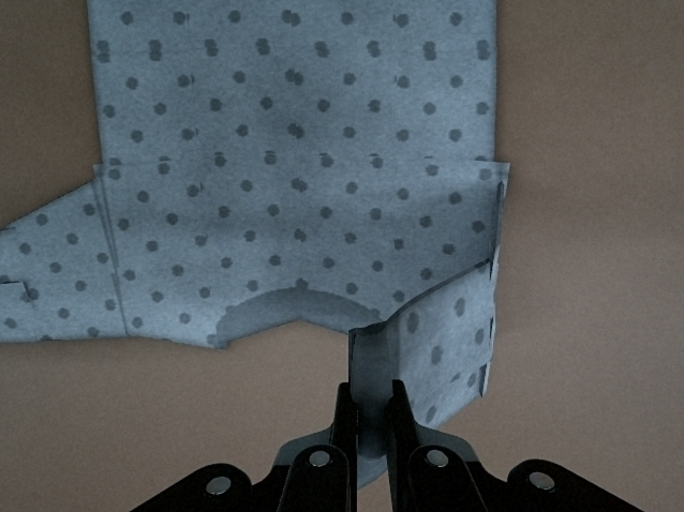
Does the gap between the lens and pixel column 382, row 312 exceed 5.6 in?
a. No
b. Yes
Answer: b. Yes
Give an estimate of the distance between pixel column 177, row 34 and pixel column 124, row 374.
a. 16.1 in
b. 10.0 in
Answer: b. 10.0 in
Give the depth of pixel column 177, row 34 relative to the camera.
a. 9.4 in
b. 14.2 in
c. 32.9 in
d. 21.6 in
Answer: a. 9.4 in
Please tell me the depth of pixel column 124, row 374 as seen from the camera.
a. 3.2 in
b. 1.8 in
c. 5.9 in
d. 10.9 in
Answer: d. 10.9 in
